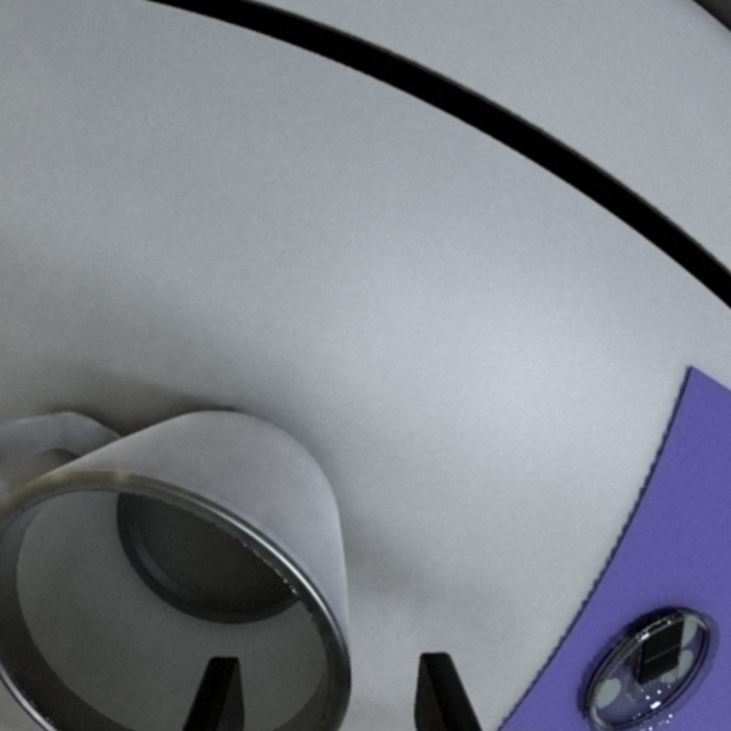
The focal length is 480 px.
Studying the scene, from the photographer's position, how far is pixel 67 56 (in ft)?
0.513

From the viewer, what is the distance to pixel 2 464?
164 mm

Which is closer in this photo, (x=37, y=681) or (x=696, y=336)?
(x=37, y=681)

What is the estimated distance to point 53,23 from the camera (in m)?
0.154

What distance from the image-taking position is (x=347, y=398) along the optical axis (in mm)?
173

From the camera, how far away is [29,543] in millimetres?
93

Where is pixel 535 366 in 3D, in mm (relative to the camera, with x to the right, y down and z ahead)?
(65, 1, 178)

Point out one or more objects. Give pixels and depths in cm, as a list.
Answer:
- clear mug lid (615, 708): 18.5 cm
- white mug (162, 582): 16.2 cm

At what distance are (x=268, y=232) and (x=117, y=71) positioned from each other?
10.4cm

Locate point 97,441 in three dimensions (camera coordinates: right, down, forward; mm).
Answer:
(-96, 28, 153)

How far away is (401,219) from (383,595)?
0.476 ft

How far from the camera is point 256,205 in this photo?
0.167 meters

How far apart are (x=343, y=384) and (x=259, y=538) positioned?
0.098 meters

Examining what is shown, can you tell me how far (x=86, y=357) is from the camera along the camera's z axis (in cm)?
16.5

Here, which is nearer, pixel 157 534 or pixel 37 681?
pixel 37 681

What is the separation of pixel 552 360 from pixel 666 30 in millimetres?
192

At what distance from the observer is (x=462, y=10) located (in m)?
0.168

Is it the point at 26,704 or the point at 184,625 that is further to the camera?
the point at 184,625
